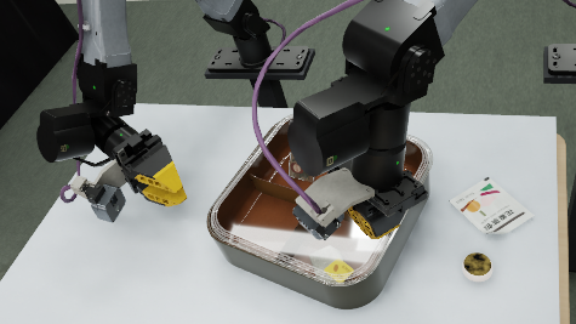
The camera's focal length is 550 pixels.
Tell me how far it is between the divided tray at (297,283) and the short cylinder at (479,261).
0.23 m

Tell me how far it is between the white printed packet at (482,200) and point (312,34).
1.52 m

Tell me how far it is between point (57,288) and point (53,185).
1.18 m

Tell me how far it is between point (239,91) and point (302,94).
0.25 m

